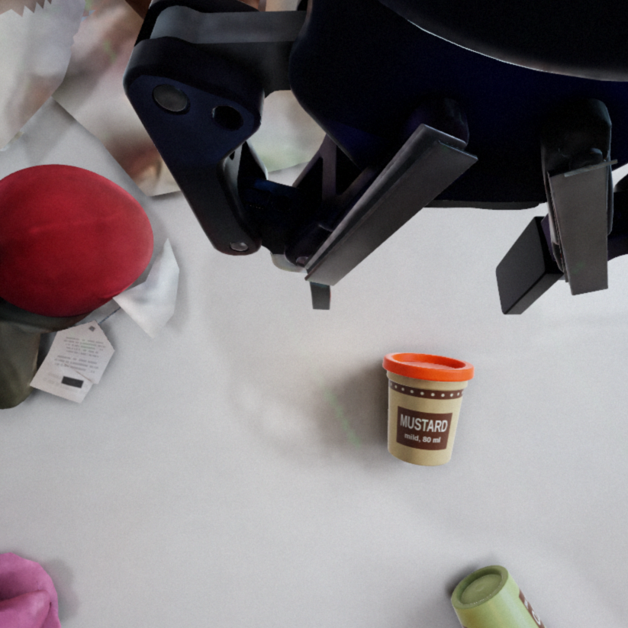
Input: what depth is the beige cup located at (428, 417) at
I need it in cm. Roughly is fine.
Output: About 22 cm.
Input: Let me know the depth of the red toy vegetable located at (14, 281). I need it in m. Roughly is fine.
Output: About 0.20 m.
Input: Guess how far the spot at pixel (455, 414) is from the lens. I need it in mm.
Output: About 227 mm.
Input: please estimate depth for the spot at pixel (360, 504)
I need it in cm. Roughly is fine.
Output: About 26 cm.
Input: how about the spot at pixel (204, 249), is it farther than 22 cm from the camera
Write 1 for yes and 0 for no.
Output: 1
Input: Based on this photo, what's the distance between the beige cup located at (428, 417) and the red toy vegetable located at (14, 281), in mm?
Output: About 213 mm.
